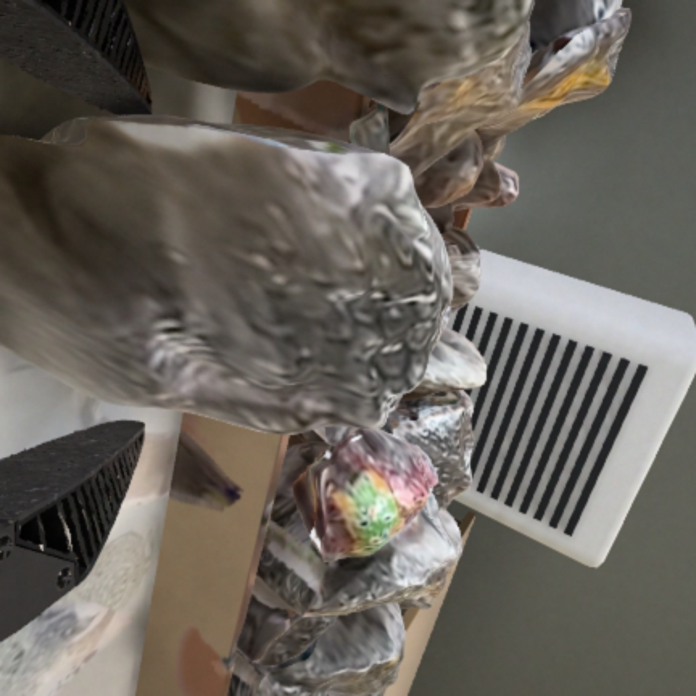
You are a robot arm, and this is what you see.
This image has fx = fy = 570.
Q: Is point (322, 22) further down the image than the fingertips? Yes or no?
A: No
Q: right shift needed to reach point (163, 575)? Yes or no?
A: No
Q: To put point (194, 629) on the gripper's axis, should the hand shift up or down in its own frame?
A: Down
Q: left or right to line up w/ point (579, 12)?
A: Right
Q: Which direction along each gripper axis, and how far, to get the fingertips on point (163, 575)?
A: 7.7 cm left, 18.6 cm down and 13.9 cm forward
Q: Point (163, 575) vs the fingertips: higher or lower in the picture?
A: Lower
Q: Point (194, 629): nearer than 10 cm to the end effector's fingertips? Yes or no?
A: No
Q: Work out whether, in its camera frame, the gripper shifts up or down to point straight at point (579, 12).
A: Up
